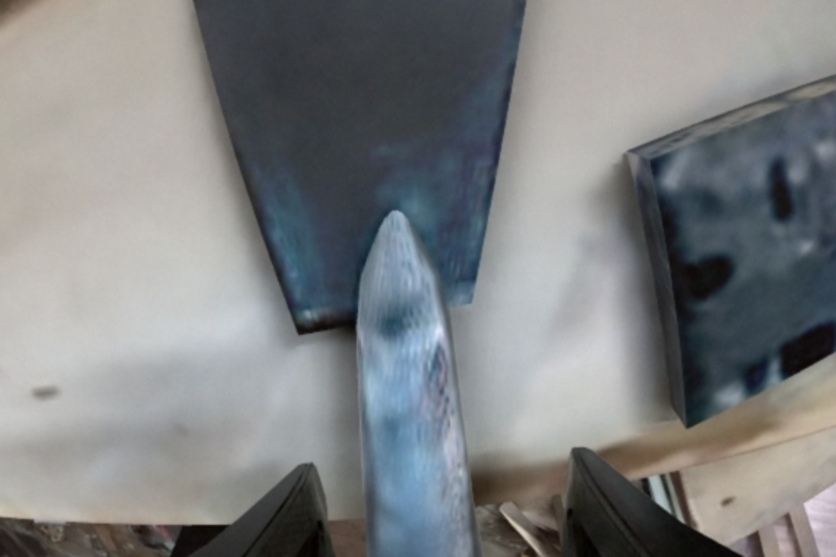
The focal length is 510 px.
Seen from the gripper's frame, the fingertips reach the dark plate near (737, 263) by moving 5.8 cm to the right, 4.5 cm up and 1.0 cm forward.
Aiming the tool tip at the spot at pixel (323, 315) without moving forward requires 2.2 cm to the left and 3.4 cm up.
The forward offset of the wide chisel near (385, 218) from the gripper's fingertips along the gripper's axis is 1.1 cm.
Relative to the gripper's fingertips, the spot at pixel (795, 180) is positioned 6.9 cm to the right, 6.3 cm up and 1.0 cm forward.
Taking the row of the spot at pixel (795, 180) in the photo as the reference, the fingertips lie below it.
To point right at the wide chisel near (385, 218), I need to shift 1.0 cm to the left and 5.1 cm up.
